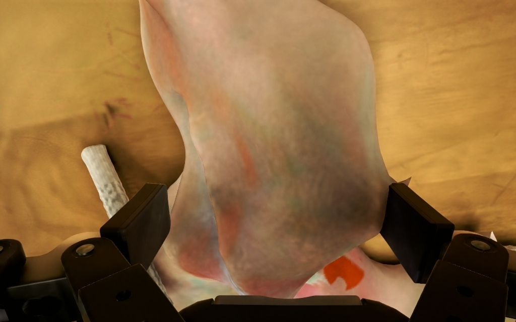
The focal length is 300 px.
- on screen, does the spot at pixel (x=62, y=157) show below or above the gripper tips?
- above
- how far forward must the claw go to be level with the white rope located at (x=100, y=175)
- 3.3 cm
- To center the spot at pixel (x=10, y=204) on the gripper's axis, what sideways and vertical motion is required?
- left 16.5 cm and down 3.4 cm
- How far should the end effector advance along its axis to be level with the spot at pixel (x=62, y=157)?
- 5.0 cm
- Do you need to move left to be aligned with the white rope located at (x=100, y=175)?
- yes
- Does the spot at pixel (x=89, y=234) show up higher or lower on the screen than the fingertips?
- lower
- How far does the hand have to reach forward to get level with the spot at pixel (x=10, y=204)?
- 5.2 cm
